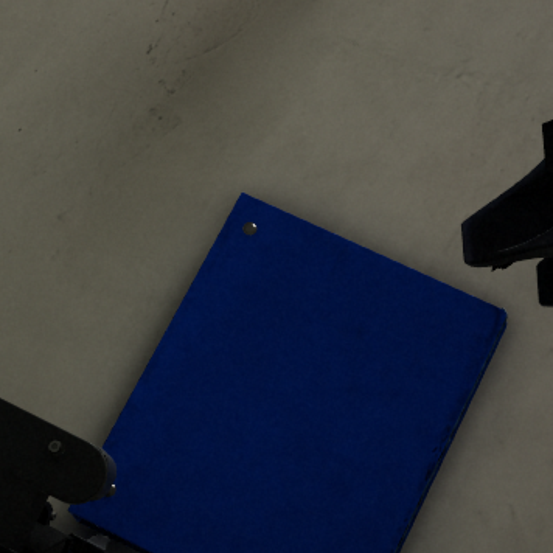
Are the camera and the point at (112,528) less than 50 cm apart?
No
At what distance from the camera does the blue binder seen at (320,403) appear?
Approximately 76.3 cm.
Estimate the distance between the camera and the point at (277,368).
Approximately 76.9 cm.
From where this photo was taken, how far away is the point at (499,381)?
The depth is 77.9 cm.
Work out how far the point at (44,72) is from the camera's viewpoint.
The depth is 86.5 cm.
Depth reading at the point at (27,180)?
I'd say 84.0 cm.
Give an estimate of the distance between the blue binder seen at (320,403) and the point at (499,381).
I'd say 9.2 cm.
